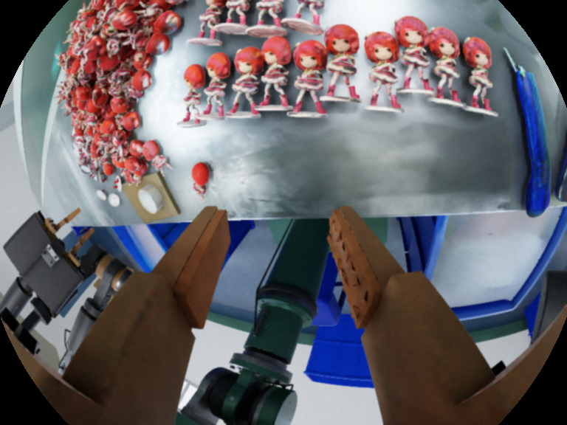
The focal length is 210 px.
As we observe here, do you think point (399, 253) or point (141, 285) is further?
point (399, 253)

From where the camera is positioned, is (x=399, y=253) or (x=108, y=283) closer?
(x=108, y=283)

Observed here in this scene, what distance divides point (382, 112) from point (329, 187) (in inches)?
2.77

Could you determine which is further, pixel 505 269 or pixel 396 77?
pixel 505 269

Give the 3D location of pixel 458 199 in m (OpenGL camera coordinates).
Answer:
(0.140, 0.010, -0.125)

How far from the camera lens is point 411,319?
0.023 m

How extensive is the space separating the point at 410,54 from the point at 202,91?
151mm

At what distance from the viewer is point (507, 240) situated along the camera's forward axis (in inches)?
11.79

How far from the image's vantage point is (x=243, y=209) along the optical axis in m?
0.203

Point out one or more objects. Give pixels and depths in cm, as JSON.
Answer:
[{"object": "short white cylinder", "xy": [151, 204], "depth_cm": 22.2}]

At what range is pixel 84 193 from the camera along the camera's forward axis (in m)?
0.358

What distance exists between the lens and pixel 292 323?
37.2 centimetres

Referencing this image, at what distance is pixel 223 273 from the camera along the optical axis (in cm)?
182.8

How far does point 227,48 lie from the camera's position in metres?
0.115

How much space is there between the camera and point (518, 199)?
0.319ft

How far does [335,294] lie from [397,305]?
162.9 cm

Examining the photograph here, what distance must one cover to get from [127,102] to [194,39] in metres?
0.122

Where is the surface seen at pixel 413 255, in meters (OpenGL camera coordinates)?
(0.460, -0.153, -0.630)
